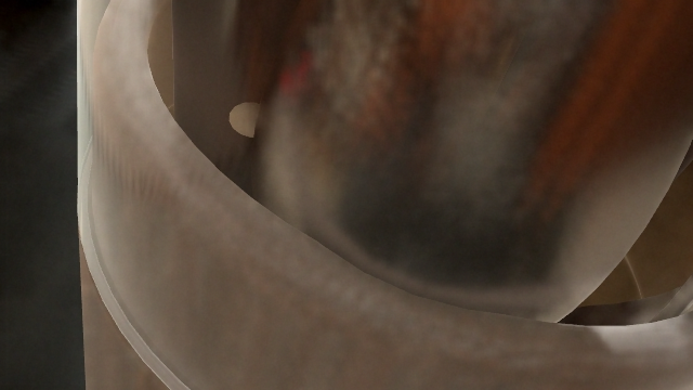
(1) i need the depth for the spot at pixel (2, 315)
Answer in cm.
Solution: 20.6 centimetres.
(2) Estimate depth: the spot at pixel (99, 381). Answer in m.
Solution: 0.095 metres.
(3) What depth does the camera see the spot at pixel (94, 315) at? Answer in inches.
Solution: 3.4 inches.
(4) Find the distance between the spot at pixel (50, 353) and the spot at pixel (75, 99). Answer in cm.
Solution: 14.4 centimetres.
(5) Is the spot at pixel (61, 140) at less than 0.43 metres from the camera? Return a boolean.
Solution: True
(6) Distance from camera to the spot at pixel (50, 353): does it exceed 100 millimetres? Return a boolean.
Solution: True
